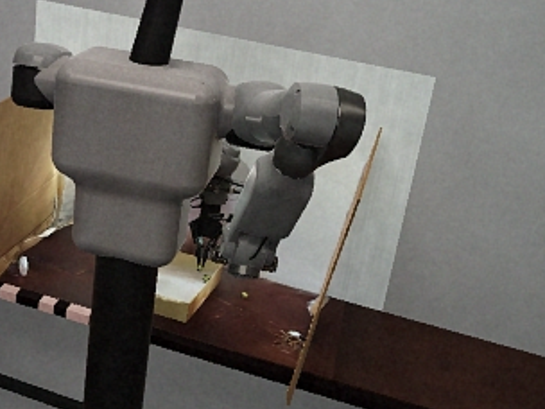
Judging from the image, how far is pixel <210, 266> from pixel <300, 171>?
A) 1ft B) 3ft C) 2ft D) 6ft
B
Depth to pixel <194, 151>, please.
A) 3ft B) 11ft C) 1ft D) 5ft
D
What's the distance between pixel <194, 151> and pixel <86, 219>?
A) 2ft B) 1ft
B
Camera-to-pixel <235, 237> range?
A) 5ft B) 3ft
A
Now determine: pixel <86, 219> or pixel <300, 171>, which is farther from the camera?
A) pixel <300, 171> B) pixel <86, 219>
B
Depth to pixel <210, 266>, please.
A) 17ft B) 8ft
B
How far away does pixel <108, 269> sit from the point where this was shot?
A) 10ft B) 6ft
B
